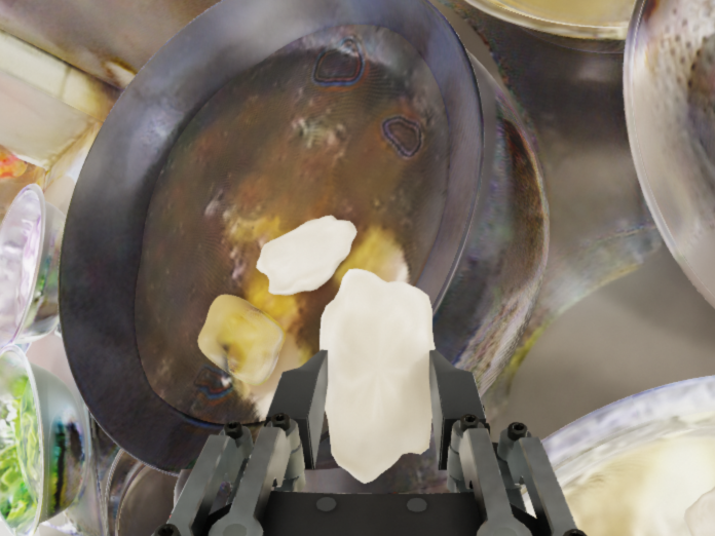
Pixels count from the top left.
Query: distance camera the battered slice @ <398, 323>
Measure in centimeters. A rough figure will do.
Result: about 18 cm
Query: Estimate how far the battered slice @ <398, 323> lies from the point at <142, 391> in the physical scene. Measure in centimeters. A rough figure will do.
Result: about 26 cm
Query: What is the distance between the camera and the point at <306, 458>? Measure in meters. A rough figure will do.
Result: about 0.13 m
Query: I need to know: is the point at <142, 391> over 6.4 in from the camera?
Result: yes
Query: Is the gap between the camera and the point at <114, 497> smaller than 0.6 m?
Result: yes
